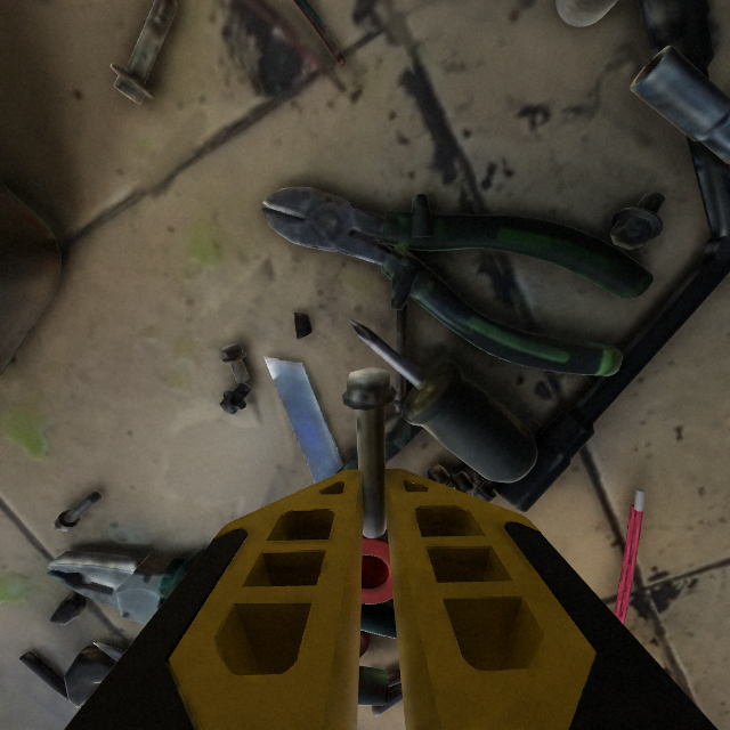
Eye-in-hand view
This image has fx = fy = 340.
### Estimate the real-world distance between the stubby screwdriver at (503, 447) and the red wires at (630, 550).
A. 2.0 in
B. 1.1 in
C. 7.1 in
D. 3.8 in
D. 3.8 in

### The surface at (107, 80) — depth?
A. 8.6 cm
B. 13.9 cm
B. 13.9 cm

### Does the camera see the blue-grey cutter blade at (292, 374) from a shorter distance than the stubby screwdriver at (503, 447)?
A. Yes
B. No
B. No

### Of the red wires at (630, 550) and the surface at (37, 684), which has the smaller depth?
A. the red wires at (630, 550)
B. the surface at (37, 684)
A. the red wires at (630, 550)

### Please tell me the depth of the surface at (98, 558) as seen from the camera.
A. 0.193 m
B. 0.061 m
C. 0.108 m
A. 0.193 m

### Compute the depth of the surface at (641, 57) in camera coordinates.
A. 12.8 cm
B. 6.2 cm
A. 12.8 cm

